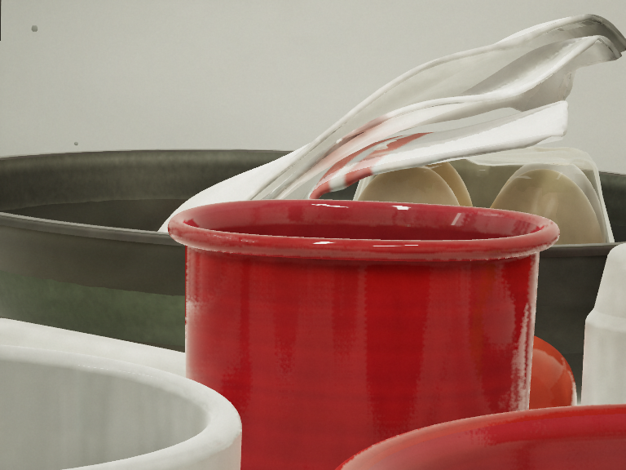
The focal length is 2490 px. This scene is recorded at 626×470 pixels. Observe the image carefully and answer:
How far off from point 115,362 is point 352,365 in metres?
0.26

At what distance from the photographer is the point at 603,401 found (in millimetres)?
675

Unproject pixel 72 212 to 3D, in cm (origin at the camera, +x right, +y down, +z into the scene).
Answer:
(-9.6, -0.9, 99.6)

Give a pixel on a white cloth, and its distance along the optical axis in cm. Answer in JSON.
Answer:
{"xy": [437, 89], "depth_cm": 96.0}

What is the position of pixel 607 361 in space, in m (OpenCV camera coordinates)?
(0.080, 0.034, 0.674)

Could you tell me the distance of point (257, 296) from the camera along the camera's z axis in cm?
55.4

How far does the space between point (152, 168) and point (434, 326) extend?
48.4 centimetres

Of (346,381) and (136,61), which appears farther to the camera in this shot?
(136,61)

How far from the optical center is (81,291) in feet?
2.55

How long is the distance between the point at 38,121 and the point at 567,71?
0.48 meters

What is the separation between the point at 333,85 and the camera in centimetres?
124.2

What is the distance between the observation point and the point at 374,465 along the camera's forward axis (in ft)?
1.34

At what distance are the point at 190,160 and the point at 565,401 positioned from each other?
0.35m

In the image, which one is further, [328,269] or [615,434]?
[328,269]

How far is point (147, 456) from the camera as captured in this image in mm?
241

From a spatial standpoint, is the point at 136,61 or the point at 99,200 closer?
the point at 99,200

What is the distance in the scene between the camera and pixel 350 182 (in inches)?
32.62

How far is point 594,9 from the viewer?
1182 millimetres
